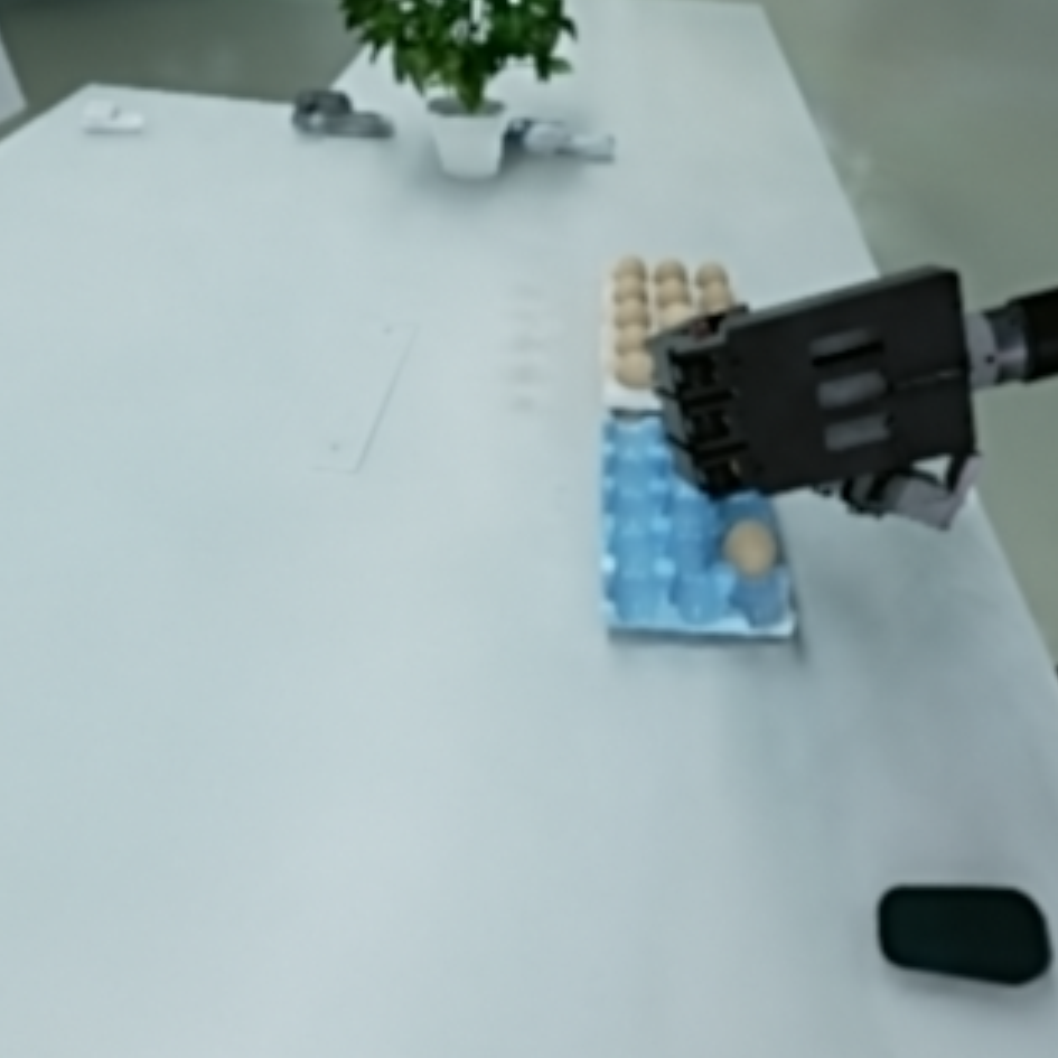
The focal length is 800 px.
how long the dark rounded block in real life
Measure in m.
0.093
